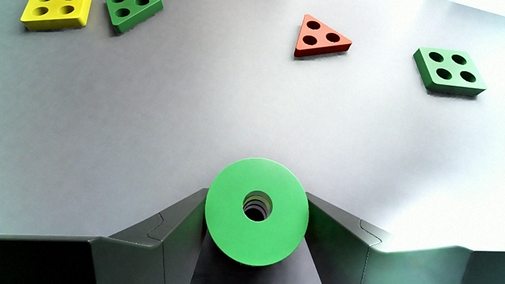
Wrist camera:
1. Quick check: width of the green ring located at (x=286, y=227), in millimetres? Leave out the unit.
44
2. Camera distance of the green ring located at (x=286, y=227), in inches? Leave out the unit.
3.4
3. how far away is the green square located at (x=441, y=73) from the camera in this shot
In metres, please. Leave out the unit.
0.177
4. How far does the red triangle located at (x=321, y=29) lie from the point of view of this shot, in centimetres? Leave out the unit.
18.7
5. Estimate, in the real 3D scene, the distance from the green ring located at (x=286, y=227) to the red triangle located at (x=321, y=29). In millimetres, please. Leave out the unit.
177
